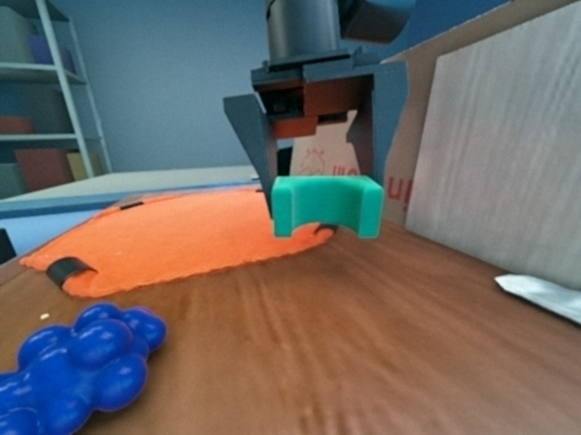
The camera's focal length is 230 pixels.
depth order the white strip seen at <544, 291> vs the blue toy grapes seen at <83, 383> - farther:
the white strip
measured depth of the orange cloth seen at <179, 238>:
22 centimetres
point <508, 133> depth estimate:
15 centimetres
range to point <336, 106>:
17 centimetres
camera range gap point <247, 194> over point <81, 269>:
26 centimetres
camera depth of point <332, 153>:
36 centimetres
lens-to-point <339, 193> distance:
14 centimetres
